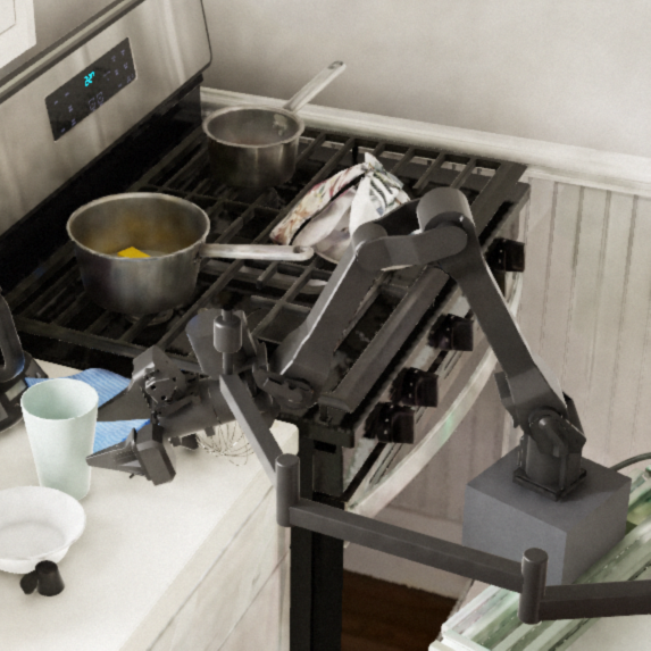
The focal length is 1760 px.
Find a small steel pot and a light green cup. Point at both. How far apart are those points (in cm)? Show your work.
Small steel pot: pixel (268, 138), depth ~ 277.0 cm
Light green cup: pixel (61, 452), depth ~ 200.9 cm
Difference in the image plane ~ 50.9 cm
Depth difference = 277.0 - 200.9 = 76.1 cm
Total distance = sqrt(difference in the image plane**2 + depth difference**2) = sqrt(50.9**2 + 76.1**2) = 91.6 cm
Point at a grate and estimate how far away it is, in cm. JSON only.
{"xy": [486, 199], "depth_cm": 263.4}
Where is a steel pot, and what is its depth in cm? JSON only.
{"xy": [115, 284], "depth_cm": 233.1}
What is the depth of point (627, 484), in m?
2.084
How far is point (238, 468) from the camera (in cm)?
211.5
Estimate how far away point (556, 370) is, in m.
3.004
